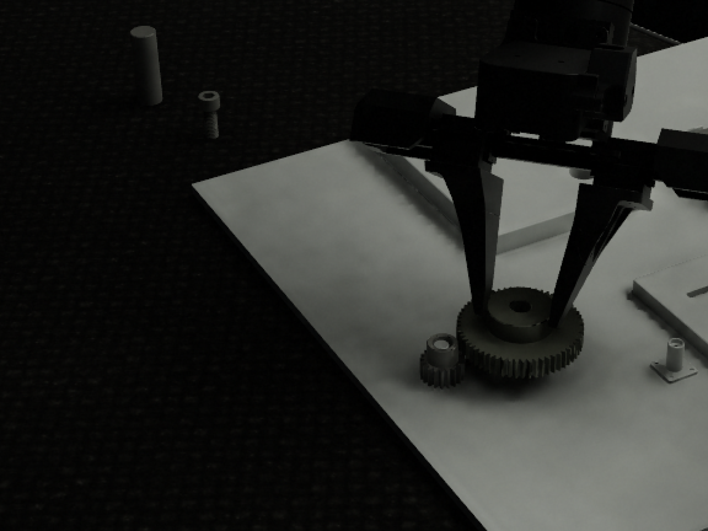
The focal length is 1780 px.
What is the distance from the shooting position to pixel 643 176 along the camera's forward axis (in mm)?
843

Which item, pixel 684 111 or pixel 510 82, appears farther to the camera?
pixel 684 111

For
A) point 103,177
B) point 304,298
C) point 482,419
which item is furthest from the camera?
point 103,177

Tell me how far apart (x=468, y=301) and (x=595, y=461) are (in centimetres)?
11.2

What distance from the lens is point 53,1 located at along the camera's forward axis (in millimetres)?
1265

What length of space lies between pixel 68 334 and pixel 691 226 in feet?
1.137

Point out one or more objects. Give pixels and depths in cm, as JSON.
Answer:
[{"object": "small grey bolt", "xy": [208, 107], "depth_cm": 108.1}, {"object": "small grey gear", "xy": [435, 361], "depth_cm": 87.0}, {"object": "grey peg", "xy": [141, 54], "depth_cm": 111.2}]

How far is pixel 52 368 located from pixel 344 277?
0.164 meters

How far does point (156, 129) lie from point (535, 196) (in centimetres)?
25.6

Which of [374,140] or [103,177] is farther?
[103,177]

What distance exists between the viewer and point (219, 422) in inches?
34.21

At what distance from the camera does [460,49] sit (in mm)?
1185

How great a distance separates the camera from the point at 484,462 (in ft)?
2.716

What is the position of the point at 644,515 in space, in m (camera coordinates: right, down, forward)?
(0.130, 0.112, 0.795)

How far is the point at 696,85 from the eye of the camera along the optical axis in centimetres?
112.1

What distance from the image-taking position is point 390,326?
91.9cm

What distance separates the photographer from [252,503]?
32.26 inches

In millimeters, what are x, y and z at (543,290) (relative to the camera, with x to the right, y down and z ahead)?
(100, 13, 941)
